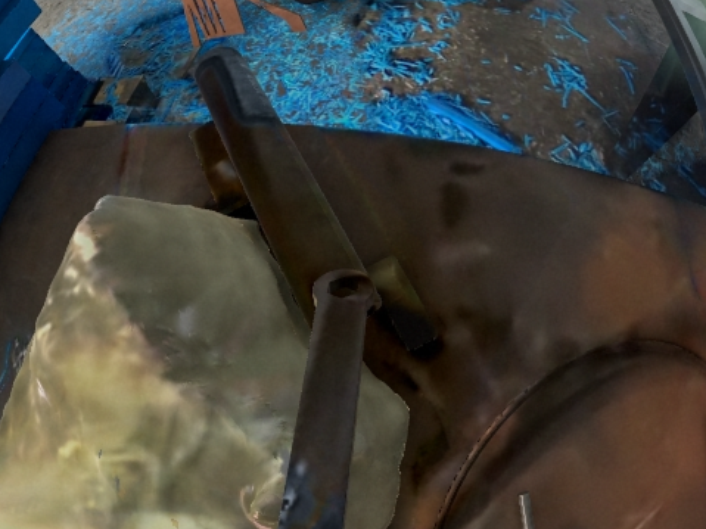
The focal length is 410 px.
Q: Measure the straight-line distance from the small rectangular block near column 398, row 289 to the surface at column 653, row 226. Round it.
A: ~23 centimetres
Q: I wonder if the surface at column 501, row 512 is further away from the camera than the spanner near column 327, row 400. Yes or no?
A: yes
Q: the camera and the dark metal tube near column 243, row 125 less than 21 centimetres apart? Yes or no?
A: no
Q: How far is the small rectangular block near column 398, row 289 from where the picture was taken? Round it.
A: ~27 centimetres
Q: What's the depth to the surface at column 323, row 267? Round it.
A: ~24 centimetres
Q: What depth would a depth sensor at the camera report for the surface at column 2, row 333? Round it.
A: ~29 centimetres
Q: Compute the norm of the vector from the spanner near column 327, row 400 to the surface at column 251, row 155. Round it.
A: ~18 centimetres
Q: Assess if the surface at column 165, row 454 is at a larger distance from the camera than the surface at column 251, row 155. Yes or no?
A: no
